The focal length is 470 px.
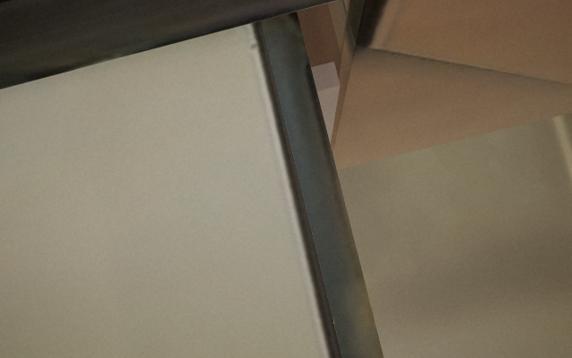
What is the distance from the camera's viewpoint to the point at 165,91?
0.311 metres

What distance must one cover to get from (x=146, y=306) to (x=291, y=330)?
0.094 m

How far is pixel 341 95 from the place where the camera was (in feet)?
1.225

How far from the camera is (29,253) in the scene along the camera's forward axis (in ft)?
1.004

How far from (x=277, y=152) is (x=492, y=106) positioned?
373mm

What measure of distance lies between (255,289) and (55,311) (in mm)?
130

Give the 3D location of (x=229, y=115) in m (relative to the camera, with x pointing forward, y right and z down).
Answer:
(0.306, -0.037, -0.041)

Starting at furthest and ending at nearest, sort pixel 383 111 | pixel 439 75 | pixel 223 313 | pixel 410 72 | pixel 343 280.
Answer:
1. pixel 383 111
2. pixel 439 75
3. pixel 410 72
4. pixel 223 313
5. pixel 343 280

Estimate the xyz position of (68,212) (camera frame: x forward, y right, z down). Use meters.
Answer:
(0.307, -0.143, 0.022)

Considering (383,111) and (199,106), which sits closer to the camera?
(199,106)

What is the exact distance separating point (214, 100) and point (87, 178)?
0.323 feet

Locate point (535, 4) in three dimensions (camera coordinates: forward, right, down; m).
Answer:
(0.260, 0.139, -0.096)

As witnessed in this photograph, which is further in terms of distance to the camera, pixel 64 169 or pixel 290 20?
pixel 64 169

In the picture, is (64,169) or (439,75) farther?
(439,75)

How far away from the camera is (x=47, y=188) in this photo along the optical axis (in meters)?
0.309

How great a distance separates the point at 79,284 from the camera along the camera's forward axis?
30.2 cm

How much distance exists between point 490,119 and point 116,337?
0.587 metres

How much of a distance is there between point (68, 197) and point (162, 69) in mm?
104

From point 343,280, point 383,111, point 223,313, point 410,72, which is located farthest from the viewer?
point 383,111

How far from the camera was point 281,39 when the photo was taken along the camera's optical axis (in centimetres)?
22.9

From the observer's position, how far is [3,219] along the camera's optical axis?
0.309 metres

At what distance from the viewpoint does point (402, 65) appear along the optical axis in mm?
314

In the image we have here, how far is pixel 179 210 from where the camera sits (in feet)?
0.991
